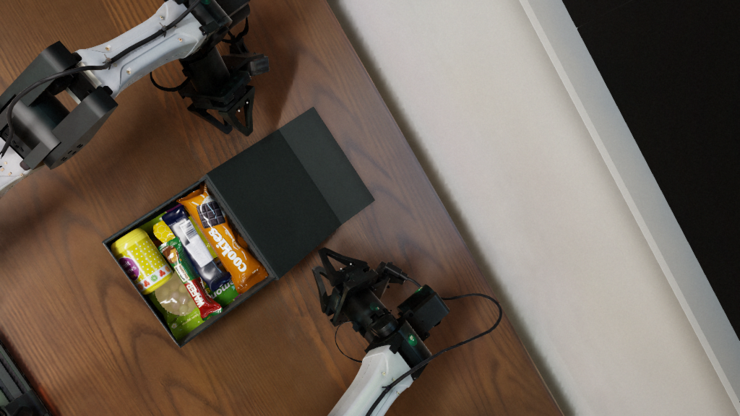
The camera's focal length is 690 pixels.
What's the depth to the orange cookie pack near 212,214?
Looks like 107.7 cm.
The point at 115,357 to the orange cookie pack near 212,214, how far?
Straight line: 27.0 cm.
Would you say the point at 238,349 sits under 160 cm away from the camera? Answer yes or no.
Yes.
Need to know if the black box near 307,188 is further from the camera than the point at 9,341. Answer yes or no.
Yes.
